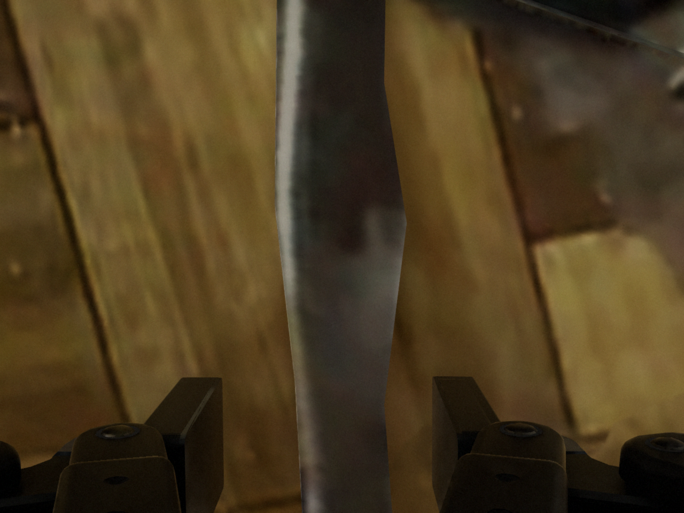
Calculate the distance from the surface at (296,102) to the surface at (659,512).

Roughly 0.10 m.

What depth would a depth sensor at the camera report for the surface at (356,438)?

Roughly 0.17 m.

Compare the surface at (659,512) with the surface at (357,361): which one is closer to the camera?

The surface at (659,512).

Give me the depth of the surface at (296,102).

Roughly 0.16 m.

